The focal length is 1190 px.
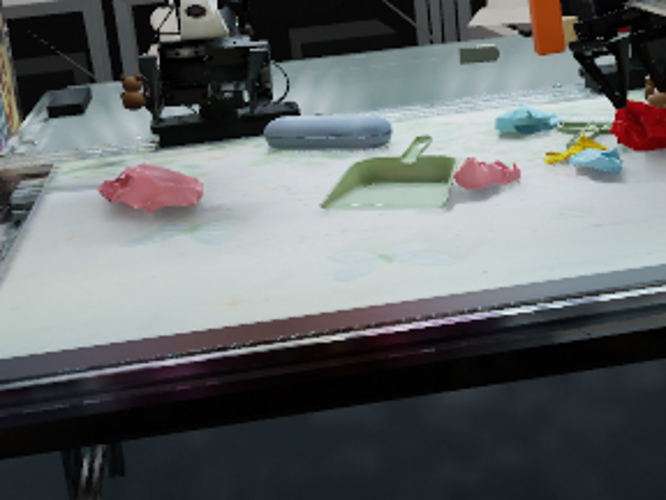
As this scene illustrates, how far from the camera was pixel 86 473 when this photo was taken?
2.045m

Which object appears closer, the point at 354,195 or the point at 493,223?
the point at 493,223

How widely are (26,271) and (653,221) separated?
0.564 metres

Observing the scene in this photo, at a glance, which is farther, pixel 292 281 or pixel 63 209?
pixel 63 209

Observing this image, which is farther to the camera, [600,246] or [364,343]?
[600,246]

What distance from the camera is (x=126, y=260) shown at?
1.097 m

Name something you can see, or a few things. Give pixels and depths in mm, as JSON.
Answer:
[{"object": "orange box", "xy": [553, 40], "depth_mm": 1979}, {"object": "light green dustpan", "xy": [426, 188], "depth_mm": 1226}, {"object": "blue-grey glasses case", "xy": [350, 133], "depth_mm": 1435}, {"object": "red paper scrap", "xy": [657, 133], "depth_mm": 1267}, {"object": "large pink paper scrap", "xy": [130, 186], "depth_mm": 1256}]

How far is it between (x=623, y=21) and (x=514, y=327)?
506 millimetres

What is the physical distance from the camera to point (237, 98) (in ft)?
5.245

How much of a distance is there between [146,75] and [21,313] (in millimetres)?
352

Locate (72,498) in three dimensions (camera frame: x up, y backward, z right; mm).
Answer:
(-427, -2084, -446)

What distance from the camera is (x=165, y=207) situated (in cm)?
127.4

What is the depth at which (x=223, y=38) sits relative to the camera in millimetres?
1278

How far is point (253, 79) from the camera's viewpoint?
4.037ft

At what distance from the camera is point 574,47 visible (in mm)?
1262

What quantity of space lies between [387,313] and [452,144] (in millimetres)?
548

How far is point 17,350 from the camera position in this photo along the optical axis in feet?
2.950

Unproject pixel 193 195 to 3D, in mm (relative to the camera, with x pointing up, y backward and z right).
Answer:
(57, -1257, -147)
